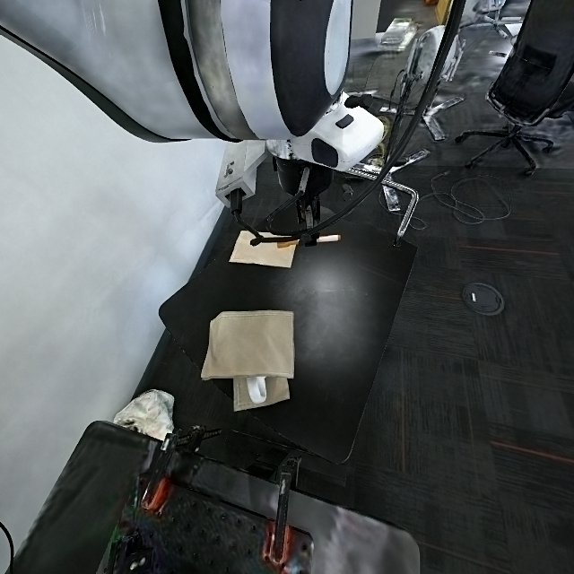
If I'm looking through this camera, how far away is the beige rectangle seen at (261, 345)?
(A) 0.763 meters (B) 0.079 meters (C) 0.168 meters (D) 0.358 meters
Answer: D
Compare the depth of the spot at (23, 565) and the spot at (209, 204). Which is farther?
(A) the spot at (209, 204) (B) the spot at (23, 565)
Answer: A
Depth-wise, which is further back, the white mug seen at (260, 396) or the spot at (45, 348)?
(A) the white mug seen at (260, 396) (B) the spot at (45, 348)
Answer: B
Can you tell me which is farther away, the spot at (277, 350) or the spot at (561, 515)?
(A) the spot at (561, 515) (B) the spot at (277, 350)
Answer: A
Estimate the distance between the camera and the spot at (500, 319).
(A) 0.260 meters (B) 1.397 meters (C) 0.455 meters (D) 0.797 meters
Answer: B
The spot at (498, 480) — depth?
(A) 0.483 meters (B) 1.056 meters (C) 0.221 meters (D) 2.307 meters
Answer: B
